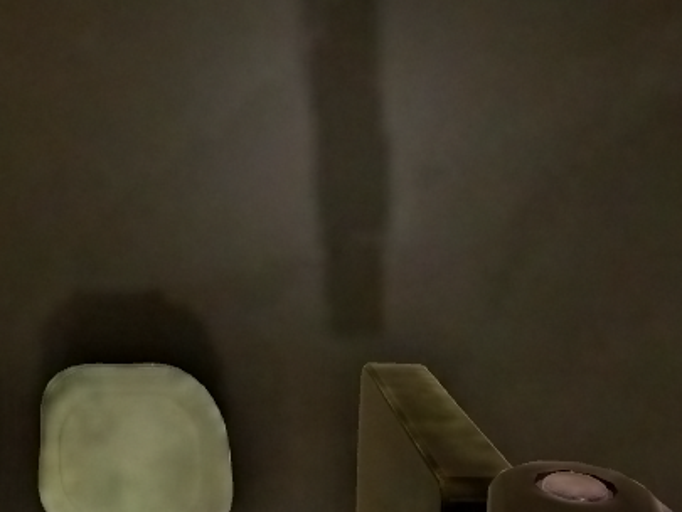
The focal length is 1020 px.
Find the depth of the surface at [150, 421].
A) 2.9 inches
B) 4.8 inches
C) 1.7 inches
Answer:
B
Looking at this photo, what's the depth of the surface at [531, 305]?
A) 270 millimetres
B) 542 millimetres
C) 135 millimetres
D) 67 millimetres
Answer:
C
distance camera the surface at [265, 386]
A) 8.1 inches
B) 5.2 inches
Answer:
B
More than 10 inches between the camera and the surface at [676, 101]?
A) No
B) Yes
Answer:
A
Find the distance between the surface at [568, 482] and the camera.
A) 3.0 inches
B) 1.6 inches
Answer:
A
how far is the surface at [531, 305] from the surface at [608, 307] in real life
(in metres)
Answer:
0.010 metres
